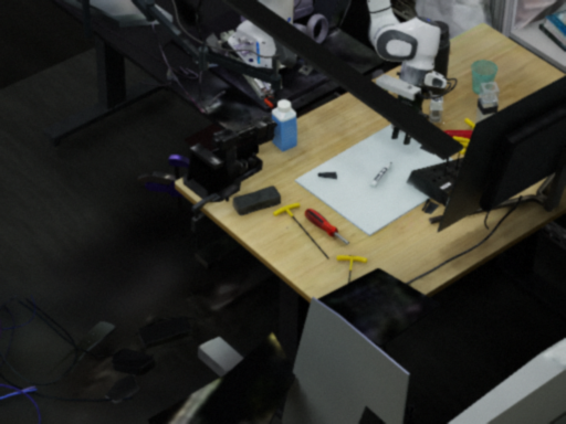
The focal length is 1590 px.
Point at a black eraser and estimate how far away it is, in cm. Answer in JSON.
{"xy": [245, 205], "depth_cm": 429.5}
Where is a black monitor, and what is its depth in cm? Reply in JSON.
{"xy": [538, 137], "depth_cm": 401.4}
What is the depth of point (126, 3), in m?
5.016
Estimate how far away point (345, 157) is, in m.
4.490
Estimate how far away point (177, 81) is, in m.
4.726
